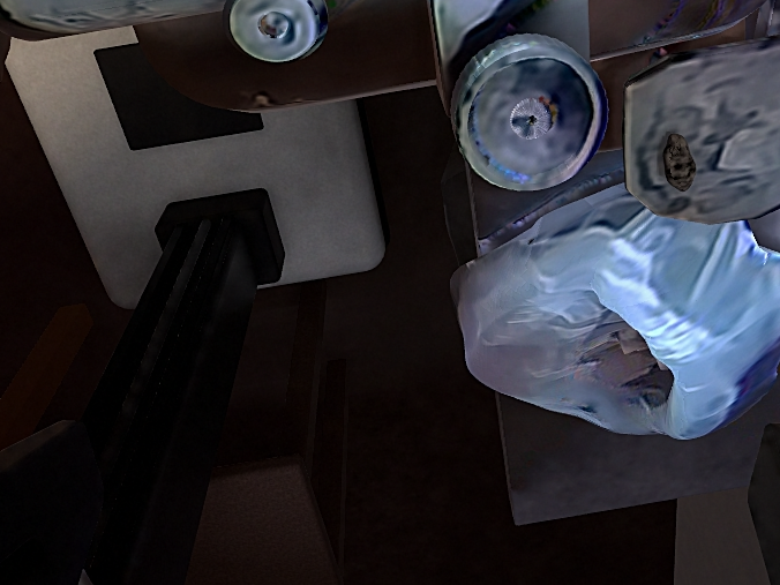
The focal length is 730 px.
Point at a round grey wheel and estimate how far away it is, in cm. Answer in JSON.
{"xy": [519, 135], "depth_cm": 23.4}
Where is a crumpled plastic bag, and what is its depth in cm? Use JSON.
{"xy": [672, 336], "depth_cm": 44.3}
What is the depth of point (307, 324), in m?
1.268
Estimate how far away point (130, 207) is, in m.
1.121
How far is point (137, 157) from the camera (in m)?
1.083
